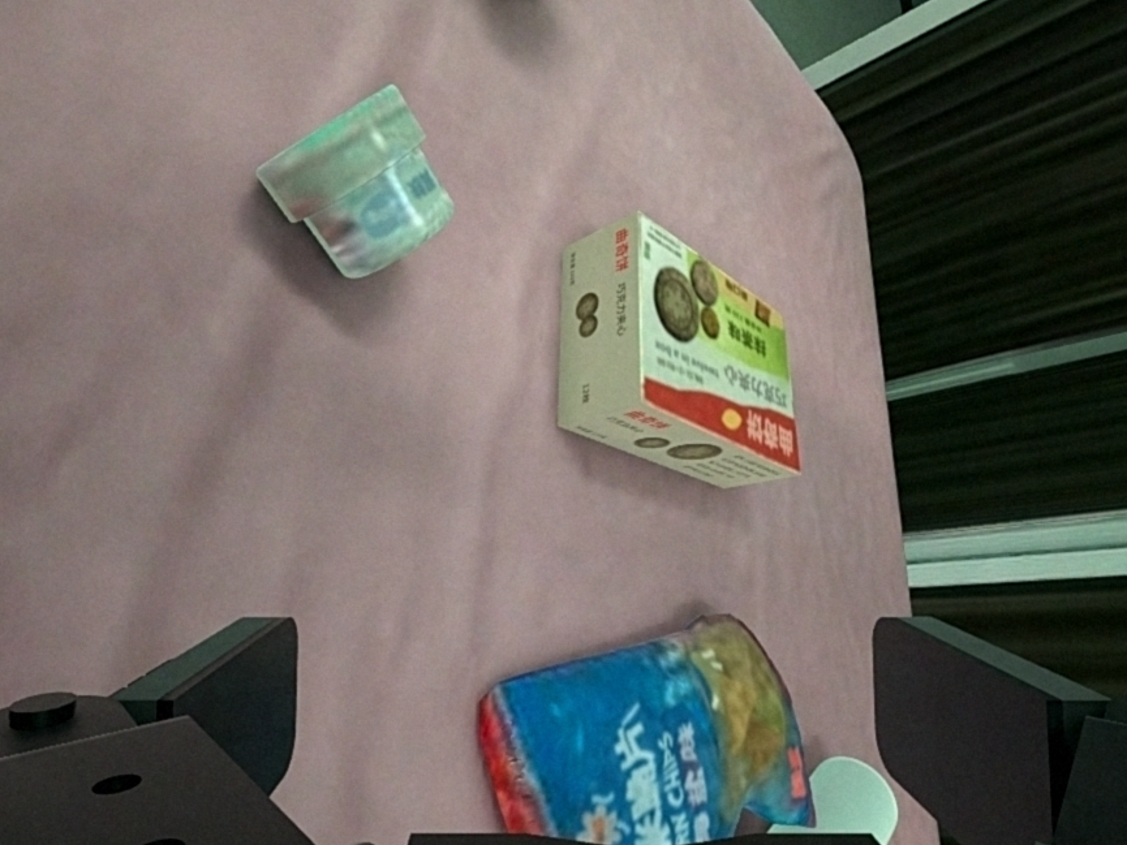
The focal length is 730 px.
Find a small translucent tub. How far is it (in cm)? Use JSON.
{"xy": [405, 188], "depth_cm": 24.0}
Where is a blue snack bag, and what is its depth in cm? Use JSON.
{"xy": [676, 744], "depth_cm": 30.1}
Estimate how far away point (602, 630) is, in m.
0.329
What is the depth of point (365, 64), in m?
0.306
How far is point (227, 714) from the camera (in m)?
0.084
